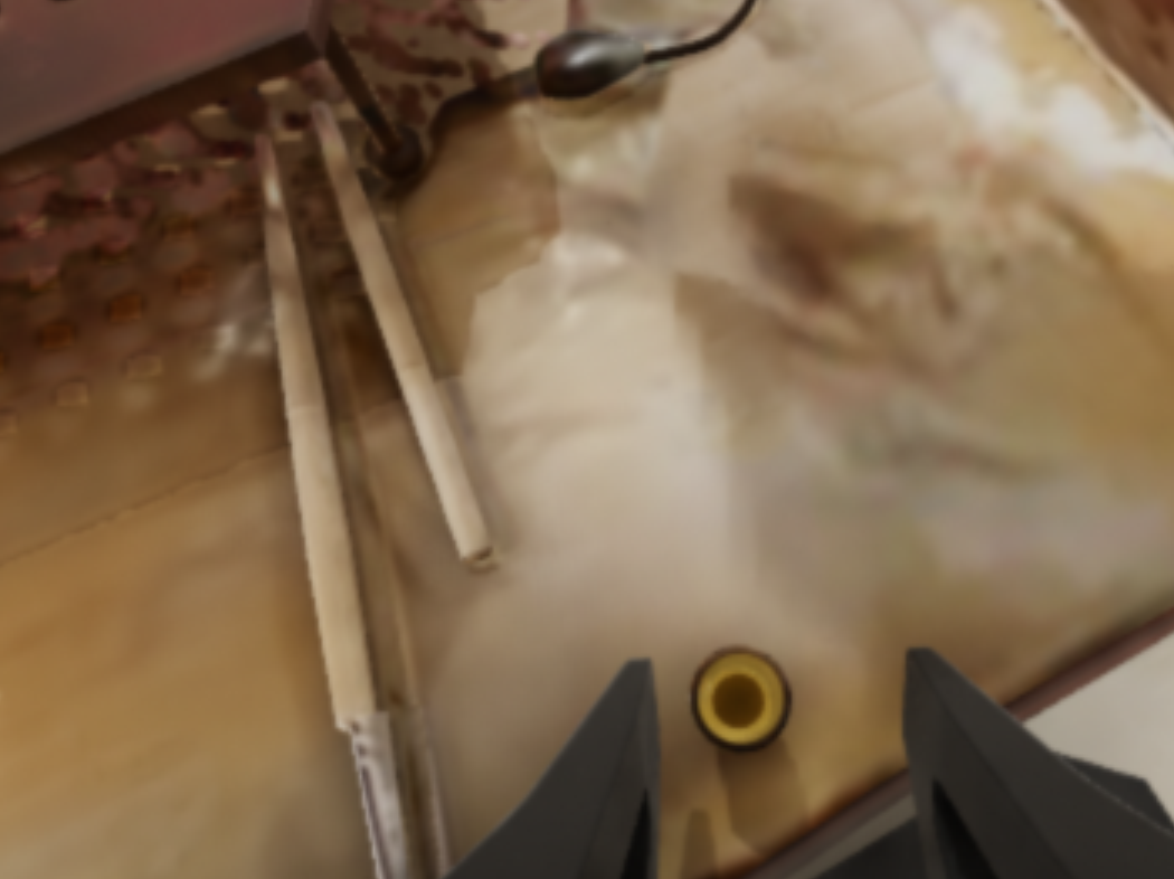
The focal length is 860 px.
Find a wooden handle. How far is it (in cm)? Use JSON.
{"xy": [427, 417], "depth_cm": 16.0}
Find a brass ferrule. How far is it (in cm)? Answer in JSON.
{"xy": [746, 696], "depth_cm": 14.5}
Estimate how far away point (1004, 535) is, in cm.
15.7
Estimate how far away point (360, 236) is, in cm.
17.4
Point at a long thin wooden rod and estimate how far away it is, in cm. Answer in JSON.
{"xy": [310, 431], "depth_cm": 15.9}
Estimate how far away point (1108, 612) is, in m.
0.152
